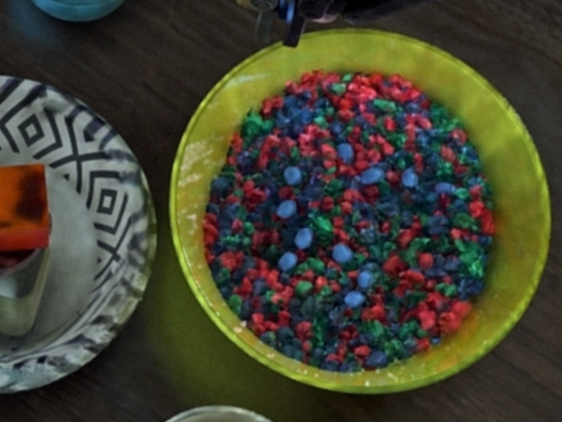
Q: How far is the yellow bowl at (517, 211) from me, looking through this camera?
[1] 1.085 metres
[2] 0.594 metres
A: 1
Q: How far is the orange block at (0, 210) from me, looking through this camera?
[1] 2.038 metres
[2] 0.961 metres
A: 2
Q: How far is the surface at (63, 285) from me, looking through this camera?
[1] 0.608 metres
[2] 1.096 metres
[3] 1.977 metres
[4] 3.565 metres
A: 2
